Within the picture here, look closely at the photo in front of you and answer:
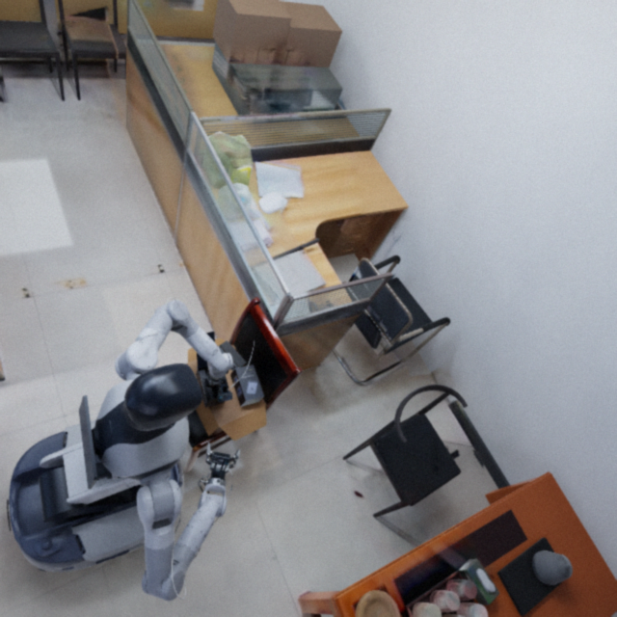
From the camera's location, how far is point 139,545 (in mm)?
2108

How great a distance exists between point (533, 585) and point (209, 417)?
1.779 m

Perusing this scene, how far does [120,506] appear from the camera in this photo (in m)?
2.056

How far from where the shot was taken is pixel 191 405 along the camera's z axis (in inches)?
51.00

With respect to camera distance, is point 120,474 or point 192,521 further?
point 192,521

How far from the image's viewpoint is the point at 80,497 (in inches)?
72.56

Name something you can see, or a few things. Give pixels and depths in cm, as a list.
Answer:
- black square slab (519, 587): 219.8 cm
- wooden chair (272, 376): 222.8 cm
- pinkish cup (444, 601): 197.5 cm

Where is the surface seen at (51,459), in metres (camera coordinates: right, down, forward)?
(-1.081, 0.635, 1.919)

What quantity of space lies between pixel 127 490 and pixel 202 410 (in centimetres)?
49.9

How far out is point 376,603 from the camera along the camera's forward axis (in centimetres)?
197.9

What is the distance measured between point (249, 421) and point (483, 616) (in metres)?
1.336

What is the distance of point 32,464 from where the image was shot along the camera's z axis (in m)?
2.012

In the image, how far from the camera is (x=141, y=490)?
1437mm

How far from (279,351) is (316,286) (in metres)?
0.530

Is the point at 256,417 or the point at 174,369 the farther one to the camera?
the point at 256,417

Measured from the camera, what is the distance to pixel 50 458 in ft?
6.276

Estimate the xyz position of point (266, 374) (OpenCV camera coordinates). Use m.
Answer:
(-0.208, 0.328, 2.266)

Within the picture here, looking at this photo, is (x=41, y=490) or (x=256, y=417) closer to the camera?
(x=41, y=490)
